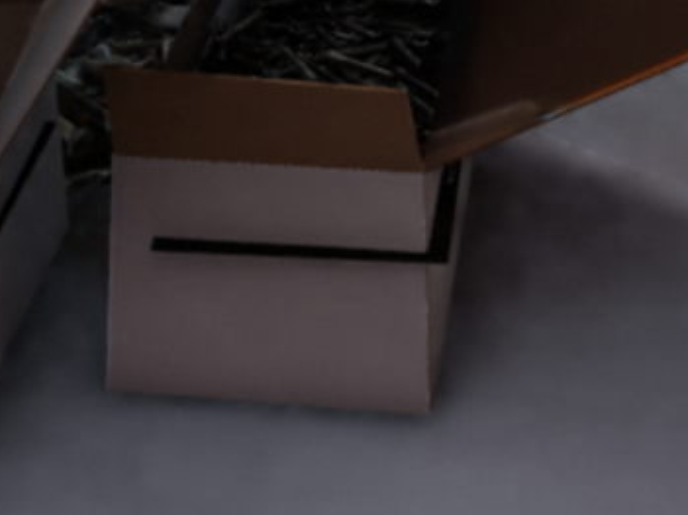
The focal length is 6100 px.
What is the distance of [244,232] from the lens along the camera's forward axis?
4.207 ft

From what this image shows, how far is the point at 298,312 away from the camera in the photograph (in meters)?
1.29

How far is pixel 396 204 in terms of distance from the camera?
127.2cm

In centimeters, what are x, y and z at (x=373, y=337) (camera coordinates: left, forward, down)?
(-0.6, 129.0, 1.7)

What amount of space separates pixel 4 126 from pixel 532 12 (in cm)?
11.7

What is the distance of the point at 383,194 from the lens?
1.27 m

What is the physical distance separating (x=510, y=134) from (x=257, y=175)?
57 mm

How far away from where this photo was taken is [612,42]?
125.5cm

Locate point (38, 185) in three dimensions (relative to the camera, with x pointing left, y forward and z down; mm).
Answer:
(67, 1338, -16)

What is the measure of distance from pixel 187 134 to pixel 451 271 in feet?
0.30

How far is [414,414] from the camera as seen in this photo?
4.257ft

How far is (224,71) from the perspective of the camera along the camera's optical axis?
1.34m

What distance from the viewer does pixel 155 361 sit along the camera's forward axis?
1.30 metres

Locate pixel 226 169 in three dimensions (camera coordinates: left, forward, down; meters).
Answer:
(0.025, 1.275, -0.018)

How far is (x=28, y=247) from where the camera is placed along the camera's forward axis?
52.52 inches

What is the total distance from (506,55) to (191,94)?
0.231 feet
